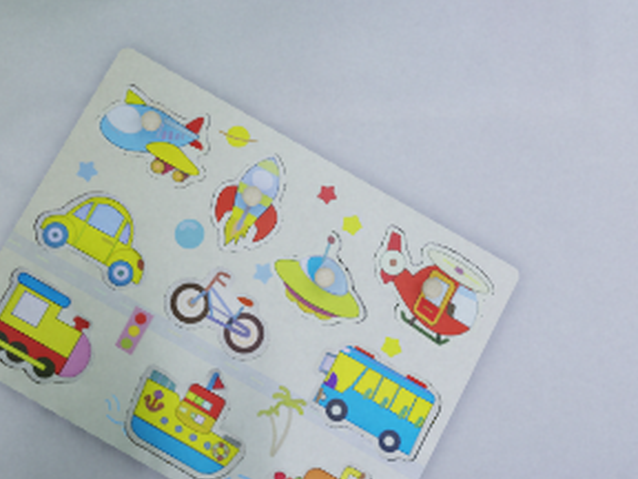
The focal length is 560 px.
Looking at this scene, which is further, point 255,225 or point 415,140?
point 415,140

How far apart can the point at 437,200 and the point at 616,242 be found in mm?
123

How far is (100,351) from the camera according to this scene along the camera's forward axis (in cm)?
33.7

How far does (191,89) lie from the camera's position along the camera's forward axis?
36.1 cm

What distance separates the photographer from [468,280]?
37.2 centimetres

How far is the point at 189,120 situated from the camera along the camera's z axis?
1.175 ft

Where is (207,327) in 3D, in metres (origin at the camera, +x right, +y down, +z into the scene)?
(-0.072, 0.055, 0.347)

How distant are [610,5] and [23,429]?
1.573ft

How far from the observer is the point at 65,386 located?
1.089ft

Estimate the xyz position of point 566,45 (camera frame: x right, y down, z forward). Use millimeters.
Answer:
(166, -132, 404)

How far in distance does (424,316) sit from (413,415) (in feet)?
0.21

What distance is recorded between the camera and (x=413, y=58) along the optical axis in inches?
15.32

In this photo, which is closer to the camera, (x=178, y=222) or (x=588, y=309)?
(x=178, y=222)

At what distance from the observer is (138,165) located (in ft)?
1.15

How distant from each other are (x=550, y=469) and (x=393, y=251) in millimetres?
171

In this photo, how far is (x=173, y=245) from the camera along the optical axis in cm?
35.0

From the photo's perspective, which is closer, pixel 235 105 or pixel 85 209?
pixel 85 209
